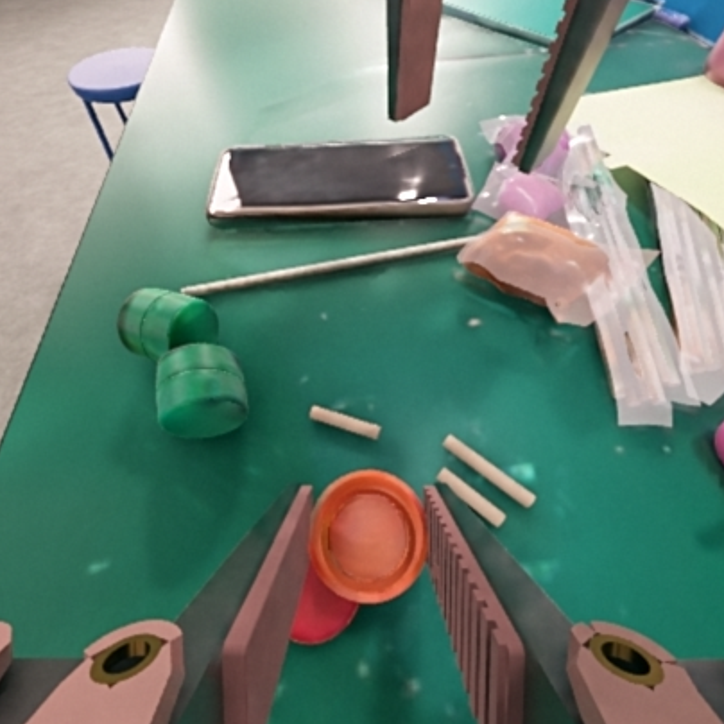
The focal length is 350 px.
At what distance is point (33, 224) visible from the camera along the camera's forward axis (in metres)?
1.463

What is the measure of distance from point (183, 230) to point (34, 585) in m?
0.191

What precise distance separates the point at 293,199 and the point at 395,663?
23.4 cm

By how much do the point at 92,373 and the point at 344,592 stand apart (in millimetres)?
157

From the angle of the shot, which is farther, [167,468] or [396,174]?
[396,174]

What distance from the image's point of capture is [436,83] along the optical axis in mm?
326

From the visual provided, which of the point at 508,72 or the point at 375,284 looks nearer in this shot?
the point at 375,284

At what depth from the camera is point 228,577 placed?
0.053 metres

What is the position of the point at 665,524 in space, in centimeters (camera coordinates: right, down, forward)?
(11.3, 6.1, 12.3)

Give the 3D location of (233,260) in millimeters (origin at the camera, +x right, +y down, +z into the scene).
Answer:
(-74, -57, 206)

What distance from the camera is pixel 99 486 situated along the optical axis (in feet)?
0.446

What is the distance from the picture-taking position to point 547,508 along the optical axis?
0.127 m

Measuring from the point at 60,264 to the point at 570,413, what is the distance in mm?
1734

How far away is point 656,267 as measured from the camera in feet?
0.641

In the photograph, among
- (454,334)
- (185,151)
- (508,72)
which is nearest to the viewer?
(454,334)

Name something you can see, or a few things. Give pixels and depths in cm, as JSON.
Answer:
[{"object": "black phone", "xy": [368, 189], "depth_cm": 22.4}, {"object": "orange packet", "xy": [533, 273], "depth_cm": 16.4}, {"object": "orange cap", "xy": [368, 536], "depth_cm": 10.1}]

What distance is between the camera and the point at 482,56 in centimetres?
35.6

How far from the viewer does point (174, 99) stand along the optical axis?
32.0cm
